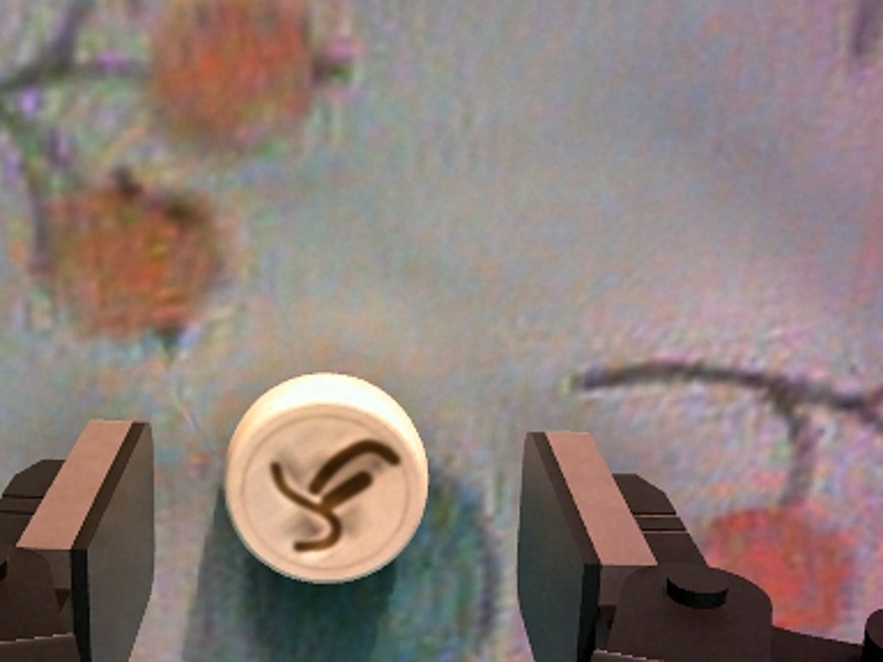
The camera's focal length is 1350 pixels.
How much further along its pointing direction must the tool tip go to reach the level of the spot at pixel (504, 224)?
0.7 inches
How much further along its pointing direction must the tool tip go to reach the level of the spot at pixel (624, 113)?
0.7 inches
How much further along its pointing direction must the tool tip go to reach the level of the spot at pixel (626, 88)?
0.7 inches
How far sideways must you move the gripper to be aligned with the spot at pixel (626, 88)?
right by 1.3 inches
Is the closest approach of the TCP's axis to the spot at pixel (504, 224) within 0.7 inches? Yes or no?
no
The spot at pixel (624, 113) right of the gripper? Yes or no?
yes
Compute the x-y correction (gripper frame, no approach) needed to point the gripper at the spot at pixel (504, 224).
right by 0.8 inches and up by 1.2 inches
